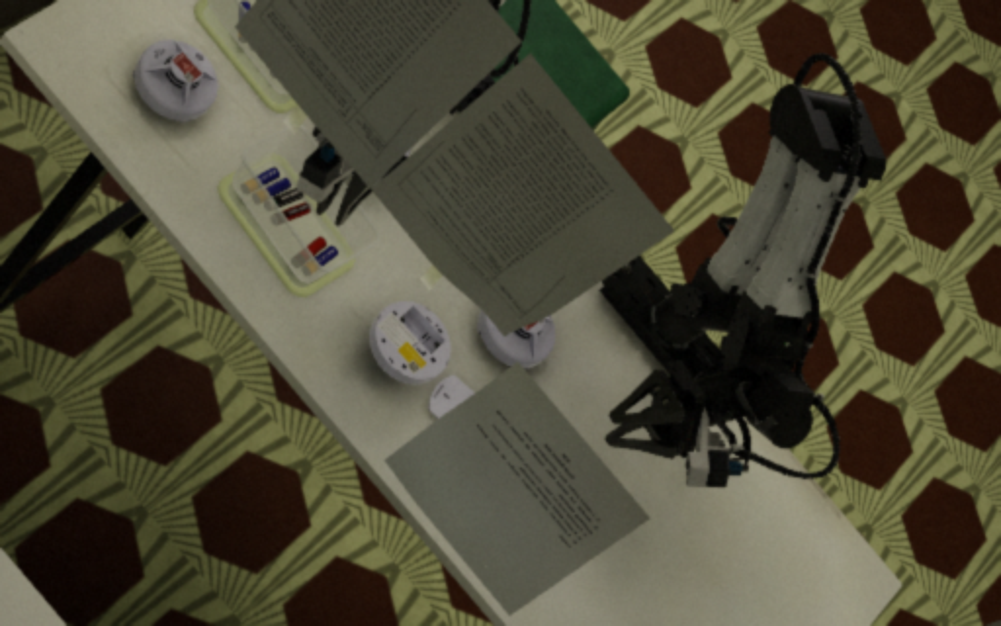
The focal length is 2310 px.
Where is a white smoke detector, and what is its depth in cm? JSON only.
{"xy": [421, 353], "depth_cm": 261.3}
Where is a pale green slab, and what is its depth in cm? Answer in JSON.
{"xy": [241, 216], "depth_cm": 261.0}
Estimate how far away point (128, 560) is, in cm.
320.2
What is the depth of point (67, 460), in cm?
321.8
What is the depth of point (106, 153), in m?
2.557
